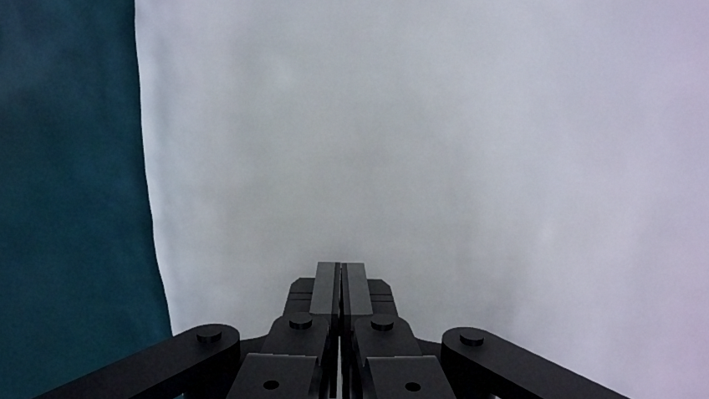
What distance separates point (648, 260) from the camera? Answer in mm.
193 millimeters.
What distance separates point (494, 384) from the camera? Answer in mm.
97 millimeters.
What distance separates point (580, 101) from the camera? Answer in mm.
178 millimeters.
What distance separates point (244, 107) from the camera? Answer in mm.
172 millimeters.
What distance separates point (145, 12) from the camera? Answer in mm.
163 millimeters.
